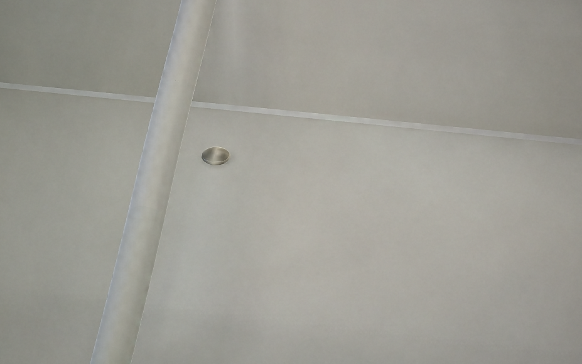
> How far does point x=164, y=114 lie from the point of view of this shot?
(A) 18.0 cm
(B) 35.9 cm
B
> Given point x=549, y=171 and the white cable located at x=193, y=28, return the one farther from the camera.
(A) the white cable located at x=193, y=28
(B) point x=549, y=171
B
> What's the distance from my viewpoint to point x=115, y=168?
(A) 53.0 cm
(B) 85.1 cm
A
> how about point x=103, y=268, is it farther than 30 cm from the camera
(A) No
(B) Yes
B
